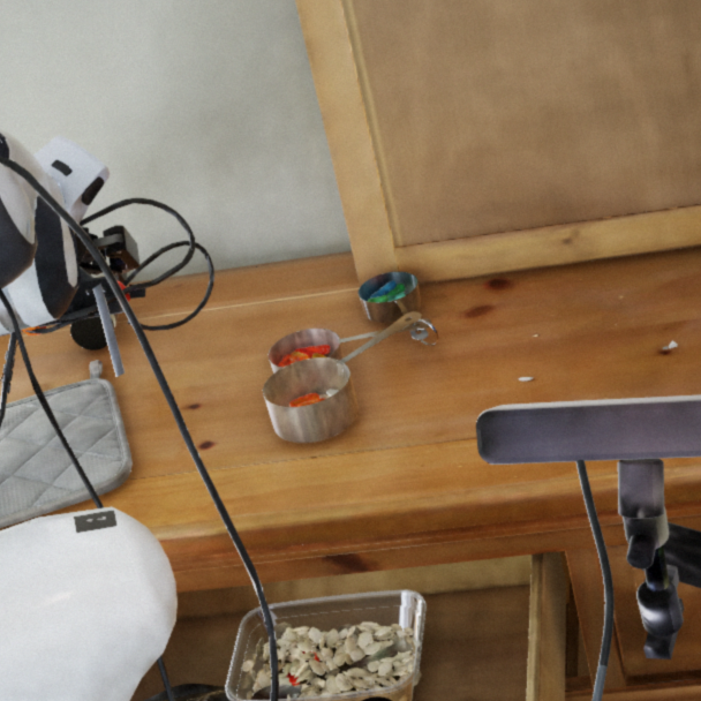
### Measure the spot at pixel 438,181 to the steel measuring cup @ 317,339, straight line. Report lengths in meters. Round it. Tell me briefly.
Around 0.2 m.

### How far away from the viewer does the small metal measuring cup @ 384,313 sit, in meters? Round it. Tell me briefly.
Looks like 1.9 m.

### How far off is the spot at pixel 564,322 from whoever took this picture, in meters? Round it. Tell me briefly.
Around 1.8 m.

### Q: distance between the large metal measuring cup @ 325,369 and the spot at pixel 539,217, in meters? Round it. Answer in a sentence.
My estimate is 0.3 m.

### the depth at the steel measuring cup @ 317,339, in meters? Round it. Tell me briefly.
1.9 m or so.

